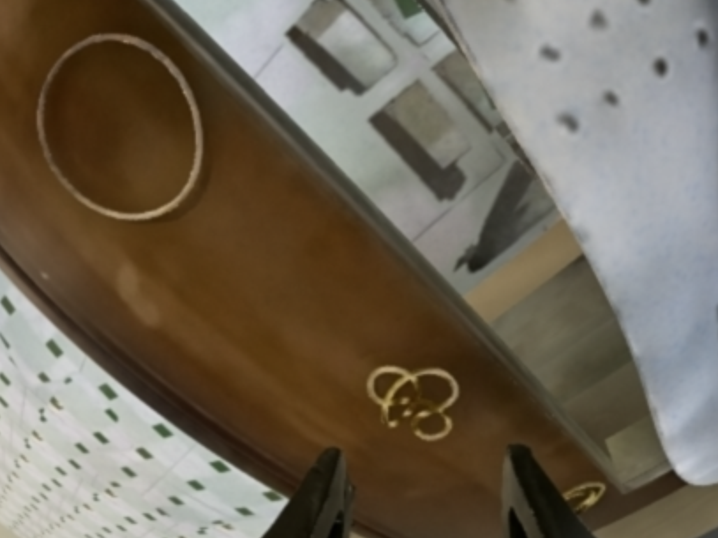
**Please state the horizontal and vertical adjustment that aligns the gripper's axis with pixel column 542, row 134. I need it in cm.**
right 2.0 centimeters, then up 7.2 centimeters

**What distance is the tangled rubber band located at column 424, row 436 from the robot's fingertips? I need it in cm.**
approximately 1.9 centimeters

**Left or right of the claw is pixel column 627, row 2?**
right

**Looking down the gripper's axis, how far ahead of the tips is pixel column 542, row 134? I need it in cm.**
approximately 1.4 centimeters

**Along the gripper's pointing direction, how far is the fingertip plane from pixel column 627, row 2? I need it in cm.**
approximately 1.3 centimeters

